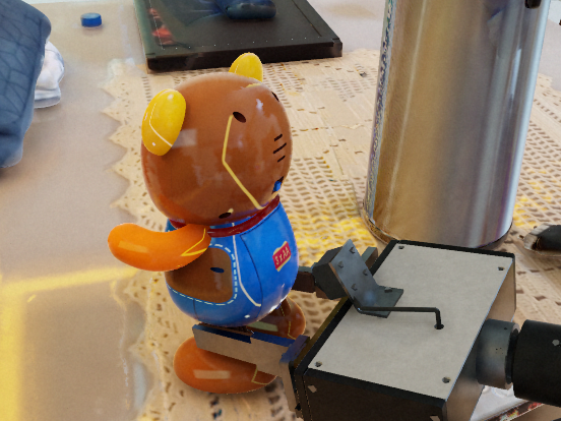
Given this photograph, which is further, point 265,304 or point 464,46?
point 464,46

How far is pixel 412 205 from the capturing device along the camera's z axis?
1.916ft

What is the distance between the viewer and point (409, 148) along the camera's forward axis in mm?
562

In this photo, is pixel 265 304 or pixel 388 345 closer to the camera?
pixel 388 345

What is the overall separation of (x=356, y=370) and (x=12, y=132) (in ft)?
1.50

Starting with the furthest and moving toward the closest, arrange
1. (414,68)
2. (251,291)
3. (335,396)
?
(414,68), (251,291), (335,396)

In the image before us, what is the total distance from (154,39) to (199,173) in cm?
62.0

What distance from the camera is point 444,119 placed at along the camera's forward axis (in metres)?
0.54

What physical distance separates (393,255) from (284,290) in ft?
0.25

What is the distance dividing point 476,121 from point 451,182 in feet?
0.18

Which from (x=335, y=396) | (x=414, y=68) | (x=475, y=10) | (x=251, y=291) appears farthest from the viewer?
(x=414, y=68)

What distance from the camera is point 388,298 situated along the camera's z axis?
424 millimetres

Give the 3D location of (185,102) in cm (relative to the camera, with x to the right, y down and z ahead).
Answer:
(-5.2, -6.0, 39.9)

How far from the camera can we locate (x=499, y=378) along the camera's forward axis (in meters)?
0.39

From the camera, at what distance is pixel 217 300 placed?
43.4 centimetres

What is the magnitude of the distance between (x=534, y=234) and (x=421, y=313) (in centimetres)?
24.0

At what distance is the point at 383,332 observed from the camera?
1.315ft

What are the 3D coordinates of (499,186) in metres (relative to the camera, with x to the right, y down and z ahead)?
(0.176, -0.019, 0.574)

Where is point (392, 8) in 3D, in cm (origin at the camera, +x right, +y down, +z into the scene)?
(8.4, -15.0, 53.3)

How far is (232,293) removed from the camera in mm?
431

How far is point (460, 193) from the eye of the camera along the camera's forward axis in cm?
56.7

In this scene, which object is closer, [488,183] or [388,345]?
[388,345]

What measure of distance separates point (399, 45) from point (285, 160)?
168 millimetres
